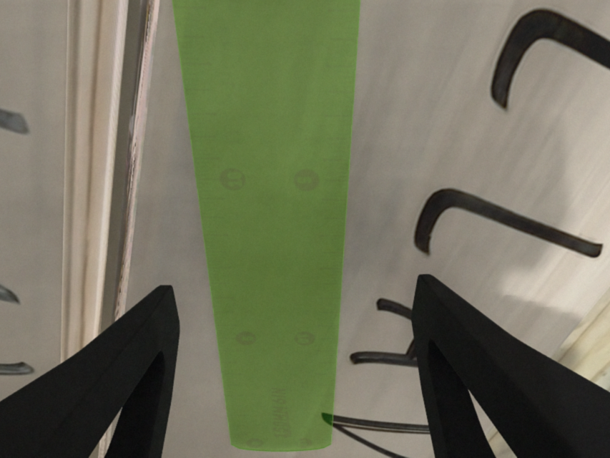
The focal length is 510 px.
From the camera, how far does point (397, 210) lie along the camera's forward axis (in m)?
0.117

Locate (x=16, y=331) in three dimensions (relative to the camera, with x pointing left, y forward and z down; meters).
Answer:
(0.077, 0.137, 0.027)

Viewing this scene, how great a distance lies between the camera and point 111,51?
0.103 meters

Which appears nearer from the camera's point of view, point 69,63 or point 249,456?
point 69,63

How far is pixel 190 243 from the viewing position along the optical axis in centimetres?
12.3

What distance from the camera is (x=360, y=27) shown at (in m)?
0.094

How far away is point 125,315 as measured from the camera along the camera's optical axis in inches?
3.82

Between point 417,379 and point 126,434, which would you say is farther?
point 417,379

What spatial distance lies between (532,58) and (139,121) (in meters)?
0.080

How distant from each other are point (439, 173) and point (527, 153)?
19 millimetres

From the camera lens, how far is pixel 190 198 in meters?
0.115

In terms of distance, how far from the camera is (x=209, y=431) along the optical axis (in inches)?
6.56

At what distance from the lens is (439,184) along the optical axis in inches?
4.45

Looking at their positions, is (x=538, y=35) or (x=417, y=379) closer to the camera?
(x=538, y=35)

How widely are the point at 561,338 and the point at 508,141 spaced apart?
0.221ft

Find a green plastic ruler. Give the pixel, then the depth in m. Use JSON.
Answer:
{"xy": [279, 235], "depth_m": 0.120}

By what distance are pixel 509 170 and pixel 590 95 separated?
21mm

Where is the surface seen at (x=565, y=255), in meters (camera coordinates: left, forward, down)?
(-0.065, 0.125, 0.007)
